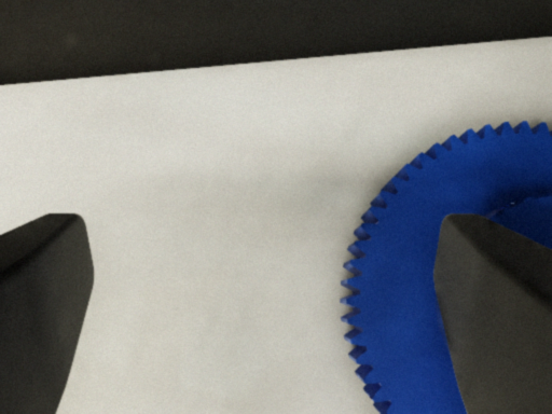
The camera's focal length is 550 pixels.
> How far do I need to slide sideways to line up with point [246, 229]? Report lengths in cm. Tell me briefly.
About 0.4 cm to the left.
> How far do I need to slide sideways to line up with point [243, 325]? Report lengths in cm. Tell me briefly.
About 0.4 cm to the left.
> Before grasping, in my camera's picture, do I need to go up or down to point straight at point [243, 325]? Tell me briefly.
Go down.
> What's the planar correction from the current tool axis to point [268, 39]? Report lengths in cm. Tell me briefly.
It needs 0.0 cm to the right and 1.6 cm up.
> Would point [243, 325] remain out ahead of the end effector after it moves 3 cm forward?
No.
> Along the gripper's pointing direction, how far is the fingertip plane from point [268, 39]? Report lengths in cm. Tell me briefly.
5.7 cm along the approach axis.
> How much approach distance remains between the fingertips and point [246, 229]? Report lengths in cm. Tell me briefly.
I'd say 2.8 cm.
